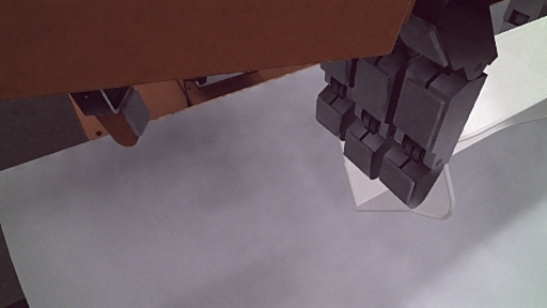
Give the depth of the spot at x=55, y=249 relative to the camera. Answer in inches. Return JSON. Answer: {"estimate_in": 12.2}
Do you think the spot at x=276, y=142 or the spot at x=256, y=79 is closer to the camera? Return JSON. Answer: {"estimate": "spot at x=276, y=142"}
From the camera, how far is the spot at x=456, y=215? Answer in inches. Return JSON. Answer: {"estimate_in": 15.6}
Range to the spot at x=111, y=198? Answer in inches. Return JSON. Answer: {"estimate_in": 13.4}
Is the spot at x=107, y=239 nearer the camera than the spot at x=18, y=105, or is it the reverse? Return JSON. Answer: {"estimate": "spot at x=107, y=239"}
